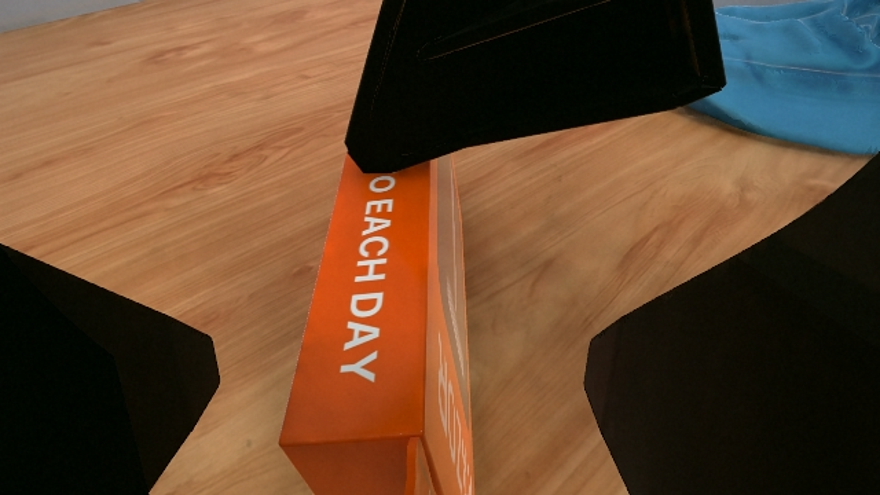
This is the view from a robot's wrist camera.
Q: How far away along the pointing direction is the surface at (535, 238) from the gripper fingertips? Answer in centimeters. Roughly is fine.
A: Roughly 16 cm ahead of the tips.
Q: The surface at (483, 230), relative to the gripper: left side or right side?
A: Right, as far as I can tell.
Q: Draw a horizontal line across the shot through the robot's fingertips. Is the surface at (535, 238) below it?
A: No.
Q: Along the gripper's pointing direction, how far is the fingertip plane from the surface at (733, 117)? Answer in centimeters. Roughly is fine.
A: Around 26 cm forward.
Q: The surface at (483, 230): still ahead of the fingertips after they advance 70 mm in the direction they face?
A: yes
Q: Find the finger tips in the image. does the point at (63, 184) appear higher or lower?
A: The point at (63, 184) is higher in the image.
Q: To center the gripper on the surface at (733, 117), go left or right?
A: The answer is right.
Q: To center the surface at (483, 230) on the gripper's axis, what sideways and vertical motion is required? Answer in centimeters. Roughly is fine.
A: In the gripper frame, pointing the fingers straight at the surface at (483, 230) calls for a shift of 3 cm to the right and 4 cm down.
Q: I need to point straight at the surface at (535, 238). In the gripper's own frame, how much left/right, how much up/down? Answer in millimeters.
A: In the tool frame, pointing the fingers straight at the surface at (535, 238) calls for a shift of 56 mm to the right and 40 mm down.
